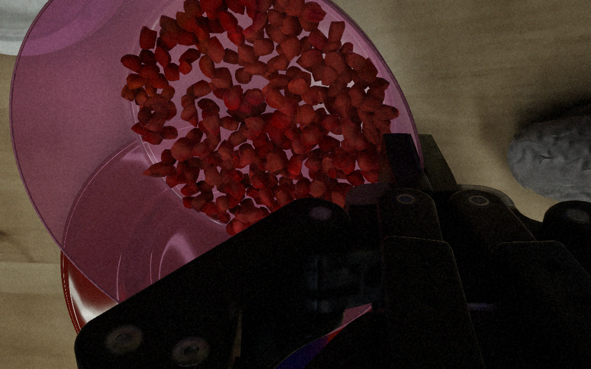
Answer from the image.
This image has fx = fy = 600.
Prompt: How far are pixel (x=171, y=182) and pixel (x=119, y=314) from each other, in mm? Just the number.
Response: 130

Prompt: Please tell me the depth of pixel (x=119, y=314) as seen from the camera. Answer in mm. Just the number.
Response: 90

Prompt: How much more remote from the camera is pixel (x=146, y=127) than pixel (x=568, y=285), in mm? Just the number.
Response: 109

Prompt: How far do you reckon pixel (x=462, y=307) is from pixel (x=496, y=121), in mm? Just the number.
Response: 211

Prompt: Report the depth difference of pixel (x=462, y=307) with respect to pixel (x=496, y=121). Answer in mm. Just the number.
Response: -193

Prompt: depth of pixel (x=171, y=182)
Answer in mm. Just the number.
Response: 217

